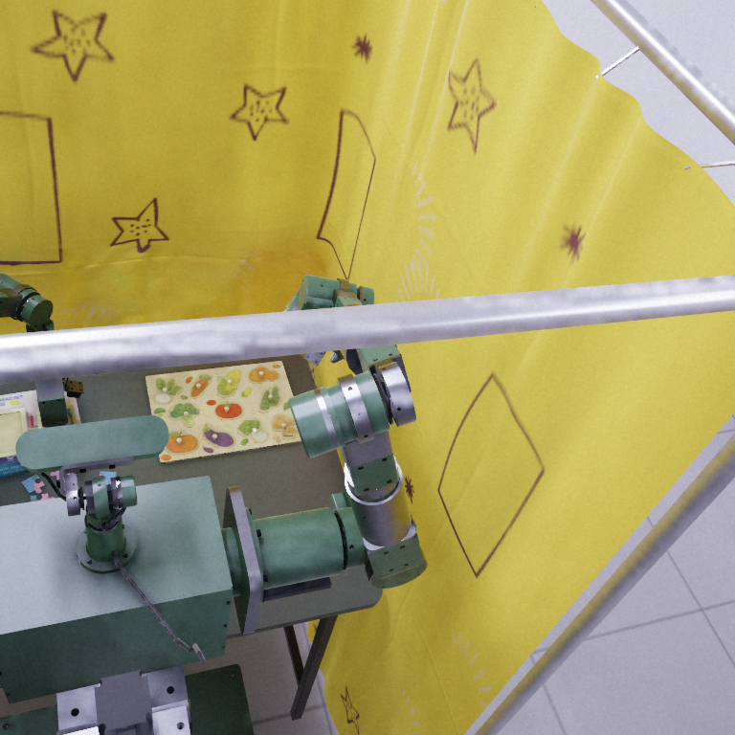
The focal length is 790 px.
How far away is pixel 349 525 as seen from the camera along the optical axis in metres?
1.08

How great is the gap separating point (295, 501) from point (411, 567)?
540 mm

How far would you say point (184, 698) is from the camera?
1.03 meters

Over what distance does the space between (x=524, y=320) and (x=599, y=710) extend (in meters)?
2.03

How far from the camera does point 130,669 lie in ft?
3.35

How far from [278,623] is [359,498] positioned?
0.58 meters

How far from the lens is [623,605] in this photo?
2.37 meters

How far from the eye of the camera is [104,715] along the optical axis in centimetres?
82.6

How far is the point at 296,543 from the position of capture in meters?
1.04

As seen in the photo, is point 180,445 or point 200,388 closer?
point 180,445

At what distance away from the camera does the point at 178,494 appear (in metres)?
1.00

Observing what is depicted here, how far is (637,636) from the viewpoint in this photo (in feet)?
7.58

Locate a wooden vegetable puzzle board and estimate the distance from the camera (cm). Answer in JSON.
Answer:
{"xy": [209, 401], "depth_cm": 165.2}

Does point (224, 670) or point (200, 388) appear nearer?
point (200, 388)

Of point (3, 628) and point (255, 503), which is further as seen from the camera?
point (255, 503)

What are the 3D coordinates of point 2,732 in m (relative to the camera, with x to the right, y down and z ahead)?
(-0.749, 0.749, 1.627)

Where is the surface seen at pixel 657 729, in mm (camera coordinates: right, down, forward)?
(780, 976, 2135)

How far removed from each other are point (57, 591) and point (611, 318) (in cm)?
71.3
